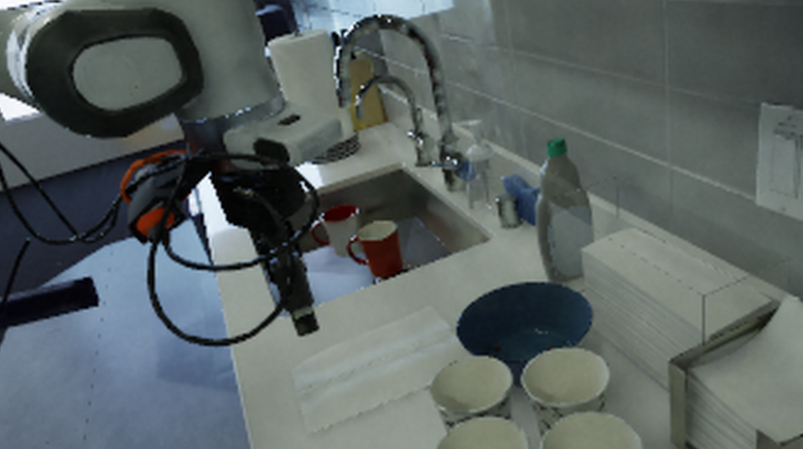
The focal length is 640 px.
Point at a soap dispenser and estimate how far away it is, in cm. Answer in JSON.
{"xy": [484, 165], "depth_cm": 122.9}
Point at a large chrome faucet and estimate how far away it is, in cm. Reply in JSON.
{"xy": [430, 60], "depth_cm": 128.1}
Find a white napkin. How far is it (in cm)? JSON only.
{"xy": [327, 398], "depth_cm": 85.2}
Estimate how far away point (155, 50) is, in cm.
44.9
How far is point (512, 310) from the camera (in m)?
0.905
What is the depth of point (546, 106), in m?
1.072
